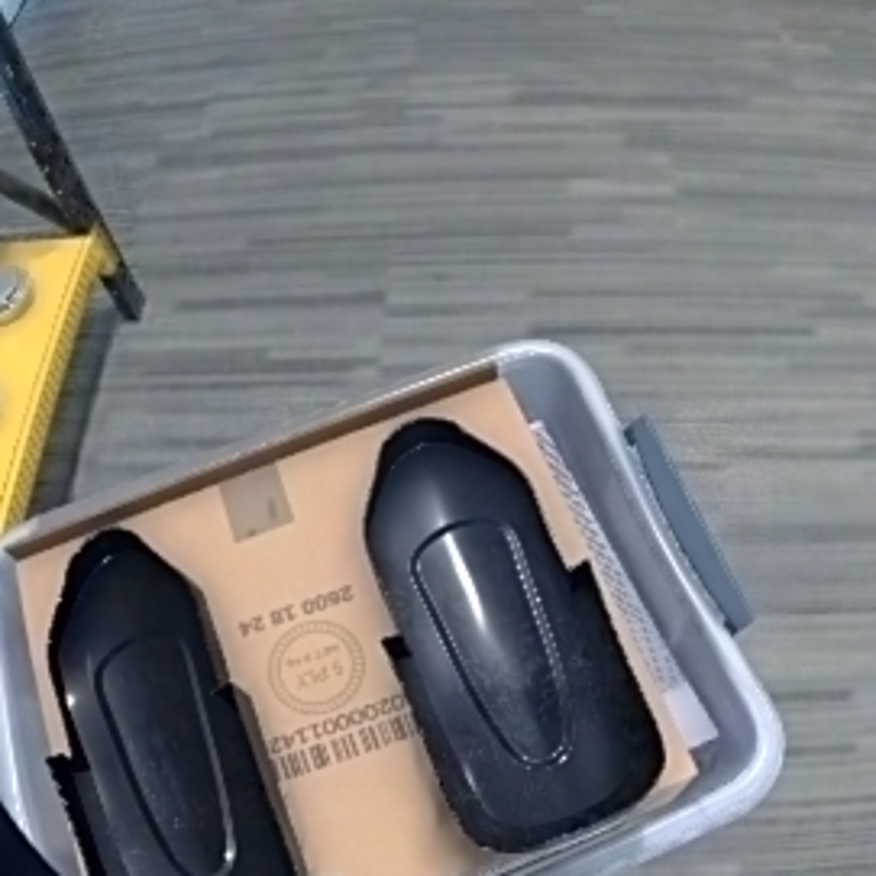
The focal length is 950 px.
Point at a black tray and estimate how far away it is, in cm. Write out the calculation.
Position in the image: (570, 738)
Edges: (394, 670), (600, 585)
Size in pixels = sqrt((600 - 394)**2 + (670 - 585)**2) = 223 px
True size ~ 14.7 cm
Depth = focal length * true size / size in pixels = 950 * 14.7 / 223 = 62.6 cm
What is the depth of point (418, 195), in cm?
162.5
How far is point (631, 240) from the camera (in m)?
1.561
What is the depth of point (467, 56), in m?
1.807
